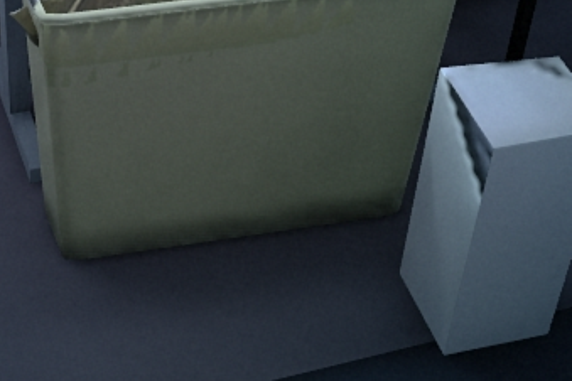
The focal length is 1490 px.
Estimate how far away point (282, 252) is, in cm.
340.3
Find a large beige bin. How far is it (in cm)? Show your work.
Position in the image: (237, 34)
Endpoints: (35, 114), (443, 45)
Apparent size = sqrt((443 - 35)^2 + (114 - 45)^2) = 414 px
Real size ≈ 87.6 cm
Depth = focal length * real size / apparent size = 1490 * 87.6 / 414 = 315.3 cm
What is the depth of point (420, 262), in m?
3.22
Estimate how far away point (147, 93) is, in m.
3.07
